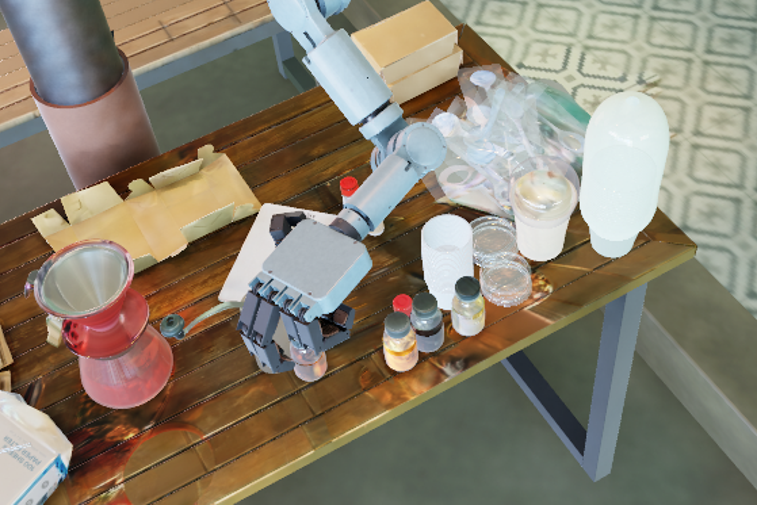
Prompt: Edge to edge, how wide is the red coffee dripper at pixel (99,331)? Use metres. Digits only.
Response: 0.14

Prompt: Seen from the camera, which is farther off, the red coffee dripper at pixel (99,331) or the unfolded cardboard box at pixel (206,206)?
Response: unfolded cardboard box

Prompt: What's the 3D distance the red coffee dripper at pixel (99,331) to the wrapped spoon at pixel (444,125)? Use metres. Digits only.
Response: 0.63

